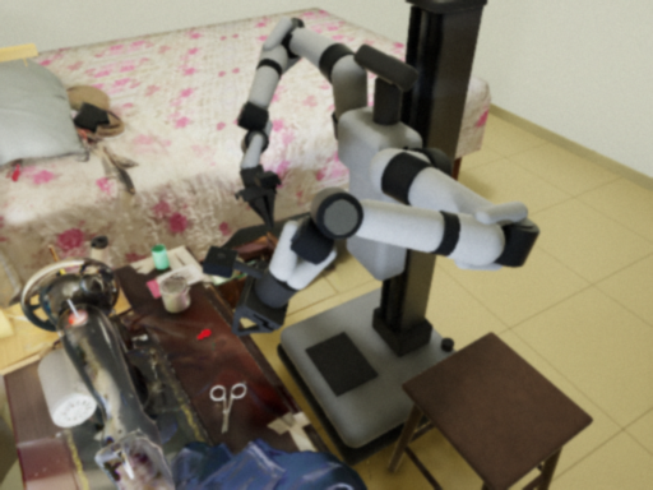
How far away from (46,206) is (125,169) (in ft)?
0.776

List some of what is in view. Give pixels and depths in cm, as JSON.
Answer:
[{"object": "wooden stool", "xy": [499, 420], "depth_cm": 115.2}, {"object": "round off-white container", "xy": [185, 303], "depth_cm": 96.6}, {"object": "small silver scissors", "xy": [227, 411], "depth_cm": 78.2}, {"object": "black sewing machine", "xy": [102, 366], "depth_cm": 64.0}]

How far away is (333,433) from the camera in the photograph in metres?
1.471

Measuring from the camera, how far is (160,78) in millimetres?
2034

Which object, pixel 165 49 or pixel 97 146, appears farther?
pixel 165 49

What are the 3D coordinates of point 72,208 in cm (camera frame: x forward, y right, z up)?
(138.7, -70.9, 10.1)

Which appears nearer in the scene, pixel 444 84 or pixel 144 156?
pixel 444 84

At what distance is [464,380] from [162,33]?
2.214 meters

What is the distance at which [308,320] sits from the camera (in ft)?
5.542

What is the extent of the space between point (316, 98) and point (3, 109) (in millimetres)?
1014

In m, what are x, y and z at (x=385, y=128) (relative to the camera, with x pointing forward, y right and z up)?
(1.059, 0.126, 0.248)

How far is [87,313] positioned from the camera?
27.22 inches

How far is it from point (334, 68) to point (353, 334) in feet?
2.871

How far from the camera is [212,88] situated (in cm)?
195.3

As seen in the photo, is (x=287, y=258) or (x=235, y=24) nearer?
(x=287, y=258)

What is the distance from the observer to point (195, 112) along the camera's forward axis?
5.842 ft

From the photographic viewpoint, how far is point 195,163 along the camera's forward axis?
1533mm

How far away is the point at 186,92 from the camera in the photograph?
6.310ft
